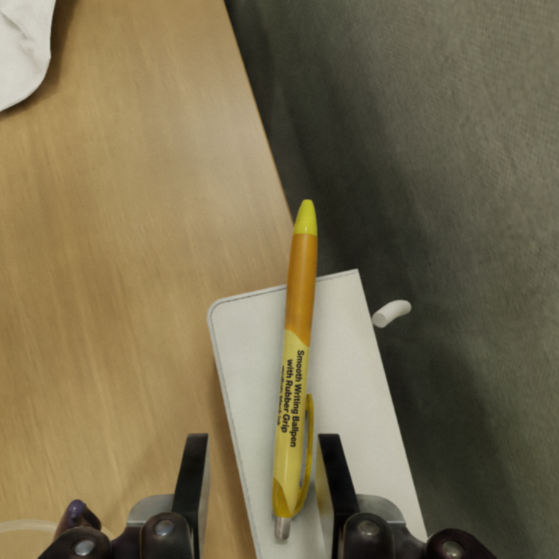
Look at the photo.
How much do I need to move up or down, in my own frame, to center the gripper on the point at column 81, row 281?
up: 1.5 cm
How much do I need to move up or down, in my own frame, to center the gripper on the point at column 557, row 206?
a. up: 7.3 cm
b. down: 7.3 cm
a
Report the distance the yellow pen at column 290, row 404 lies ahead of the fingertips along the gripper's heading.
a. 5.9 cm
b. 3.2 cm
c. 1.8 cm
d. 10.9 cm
b
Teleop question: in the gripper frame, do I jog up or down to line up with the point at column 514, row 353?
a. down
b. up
a
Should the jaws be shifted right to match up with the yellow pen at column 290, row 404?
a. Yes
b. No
a
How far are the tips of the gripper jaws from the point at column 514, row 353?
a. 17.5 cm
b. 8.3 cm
a
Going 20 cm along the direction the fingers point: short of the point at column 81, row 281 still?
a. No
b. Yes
a
